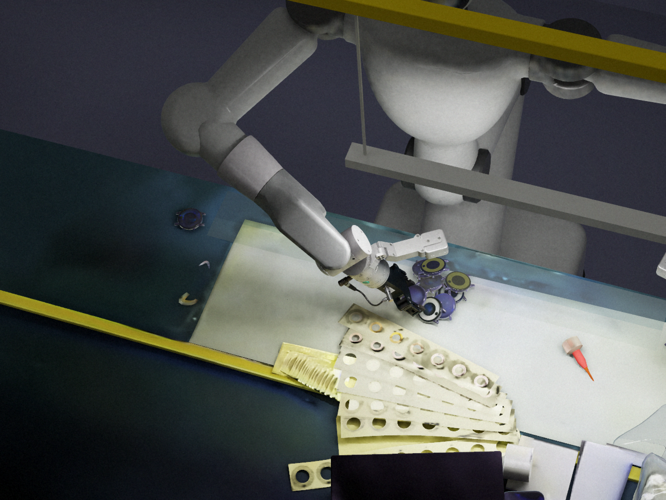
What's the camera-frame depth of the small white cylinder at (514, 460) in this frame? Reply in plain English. The camera is 287 cm from the small white cylinder at (514, 460).
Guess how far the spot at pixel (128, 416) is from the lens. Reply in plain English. 304 cm, roughly.
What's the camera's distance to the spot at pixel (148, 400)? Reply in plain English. 306 cm, roughly.
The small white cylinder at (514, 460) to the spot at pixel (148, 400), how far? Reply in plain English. Just about 68 cm.
